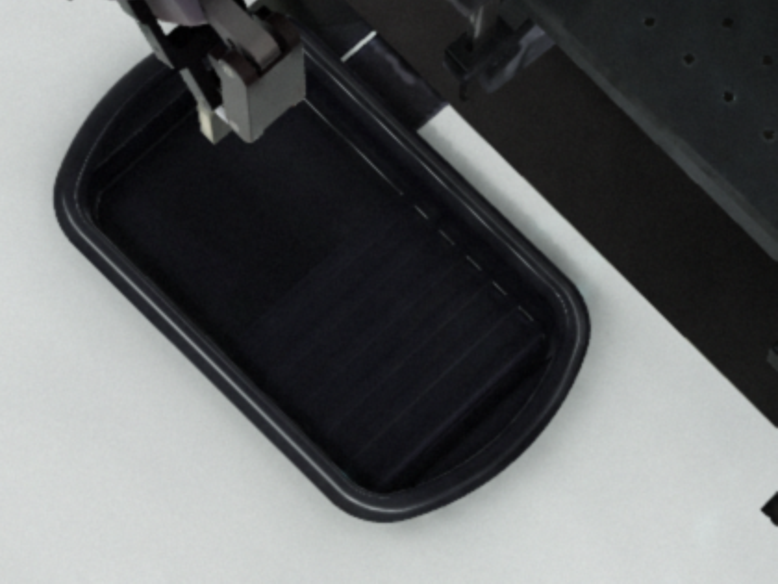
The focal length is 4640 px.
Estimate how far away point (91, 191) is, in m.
2.17
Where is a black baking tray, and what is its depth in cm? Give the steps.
Position in the image: (351, 225)
Endpoints: (129, 69), (517, 457)
Apparent size = sqrt((517 - 129)**2 + (457 - 69)**2) = 549 px
True size ~ 25.8 cm
Distance = focal length * true size / apparent size = 4640 * 25.8 / 549 = 218.1 cm
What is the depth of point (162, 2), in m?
1.58
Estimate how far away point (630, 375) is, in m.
2.15
